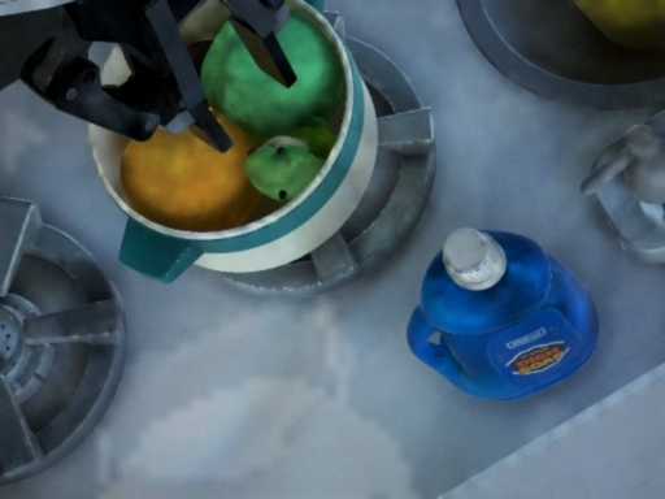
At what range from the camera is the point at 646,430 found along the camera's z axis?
1.241m

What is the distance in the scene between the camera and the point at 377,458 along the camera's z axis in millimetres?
1202

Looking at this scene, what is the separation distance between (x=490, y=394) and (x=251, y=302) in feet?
0.449

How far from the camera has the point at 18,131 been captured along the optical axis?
1.314m

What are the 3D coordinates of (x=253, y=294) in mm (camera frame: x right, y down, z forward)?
(-37, 21, 1247)

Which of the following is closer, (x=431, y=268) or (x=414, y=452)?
(x=431, y=268)

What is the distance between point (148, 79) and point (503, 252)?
6.38 inches

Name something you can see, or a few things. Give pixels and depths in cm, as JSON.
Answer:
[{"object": "green plush toy", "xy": [285, 169], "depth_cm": 115.8}, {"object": "blue bottle", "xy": [526, 339], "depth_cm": 113.2}]

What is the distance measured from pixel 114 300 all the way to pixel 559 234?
0.678ft

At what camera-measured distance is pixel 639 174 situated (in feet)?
3.818

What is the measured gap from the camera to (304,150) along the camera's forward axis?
1.180 metres

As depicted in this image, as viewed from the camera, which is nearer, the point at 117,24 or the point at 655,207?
the point at 117,24

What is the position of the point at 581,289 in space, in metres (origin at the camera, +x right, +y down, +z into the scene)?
(0.107, 0.017, 1.158)

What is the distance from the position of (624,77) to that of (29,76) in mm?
345

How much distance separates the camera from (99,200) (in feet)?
4.227

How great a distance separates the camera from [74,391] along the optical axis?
1.257 m

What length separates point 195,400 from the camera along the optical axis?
4.060ft

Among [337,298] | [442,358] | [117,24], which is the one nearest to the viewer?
[117,24]
